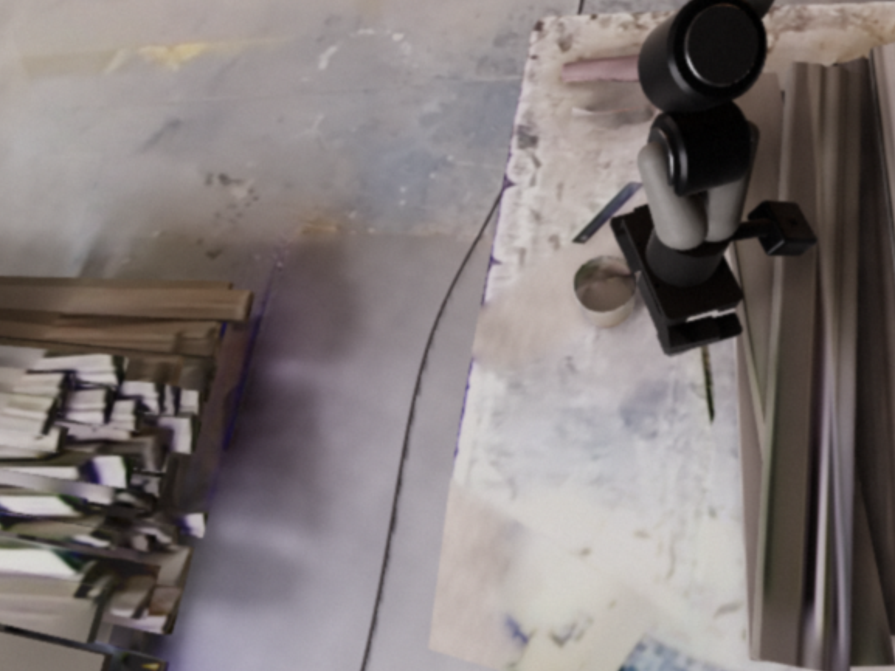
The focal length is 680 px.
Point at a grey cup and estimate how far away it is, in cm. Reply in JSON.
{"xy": [597, 281], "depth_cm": 74.9}
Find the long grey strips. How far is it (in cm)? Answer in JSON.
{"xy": [822, 98], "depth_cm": 70.4}
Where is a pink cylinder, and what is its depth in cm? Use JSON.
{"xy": [616, 68], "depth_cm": 80.8}
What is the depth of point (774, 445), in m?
0.596
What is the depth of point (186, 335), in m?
1.583
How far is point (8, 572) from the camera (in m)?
1.339
